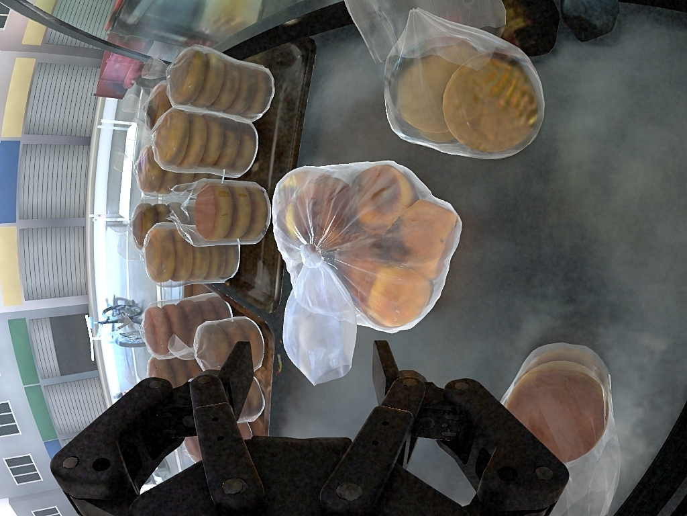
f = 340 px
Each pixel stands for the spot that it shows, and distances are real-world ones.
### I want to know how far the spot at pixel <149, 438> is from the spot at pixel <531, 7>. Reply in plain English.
About 34.2 cm, straight-line.

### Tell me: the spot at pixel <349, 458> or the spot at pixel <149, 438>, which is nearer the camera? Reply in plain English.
The spot at pixel <349, 458> sits closer.

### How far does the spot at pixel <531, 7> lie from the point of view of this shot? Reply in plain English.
About 17.5 cm.

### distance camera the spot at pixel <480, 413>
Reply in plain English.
It's roughly 9.1 cm from the lens.

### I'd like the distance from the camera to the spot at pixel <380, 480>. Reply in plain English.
Looks like 6.5 cm.

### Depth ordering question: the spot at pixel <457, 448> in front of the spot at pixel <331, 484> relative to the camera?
no

